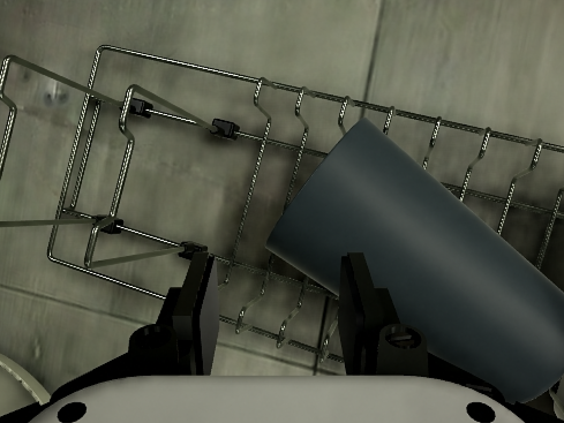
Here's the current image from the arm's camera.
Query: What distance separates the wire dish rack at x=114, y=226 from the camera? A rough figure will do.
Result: Approx. 35 centimeters.
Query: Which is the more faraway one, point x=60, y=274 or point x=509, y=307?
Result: Point x=60, y=274.
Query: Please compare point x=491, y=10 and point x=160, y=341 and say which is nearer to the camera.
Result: Point x=160, y=341.
